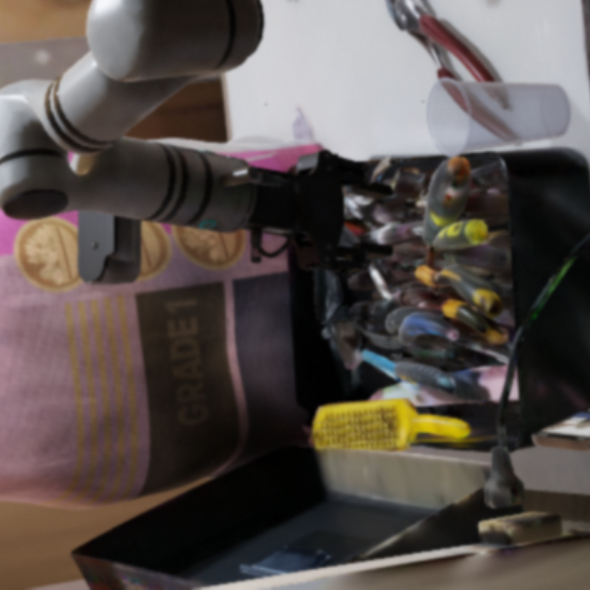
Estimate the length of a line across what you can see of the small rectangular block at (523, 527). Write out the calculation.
Actual size ≈ 6.4 cm
Endpoints: (479, 536), (561, 520)
Size in pixels = sqrt((561 - 479)^2 + (536 - 520)^2) = 84 px
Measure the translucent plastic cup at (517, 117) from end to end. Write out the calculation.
Actual size ≈ 11.3 cm
Endpoints: (427, 117), (570, 117)
Size in pixels = 570 - 427 = 143 px
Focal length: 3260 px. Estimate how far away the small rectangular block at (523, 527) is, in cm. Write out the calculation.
Distance = focal length * actual size / size in pixels = 3260 * 6.4 / 84 = 248.4 cm
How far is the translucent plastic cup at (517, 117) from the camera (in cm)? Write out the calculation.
Distance = focal length * actual size / size in pixels = 3260 * 11.3 / 143 = 257.6 cm
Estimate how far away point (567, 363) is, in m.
2.555
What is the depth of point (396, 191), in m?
2.732
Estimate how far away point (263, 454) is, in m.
2.854
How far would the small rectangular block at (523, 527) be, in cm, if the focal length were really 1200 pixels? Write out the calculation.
Distance = focal length * actual size / size in pixels = 1200 * 6.4 / 84 = 91.4 cm
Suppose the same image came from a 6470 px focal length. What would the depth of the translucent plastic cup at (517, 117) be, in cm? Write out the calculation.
Distance = focal length * actual size / size in pixels = 6470 * 11.3 / 143 = 511.3 cm
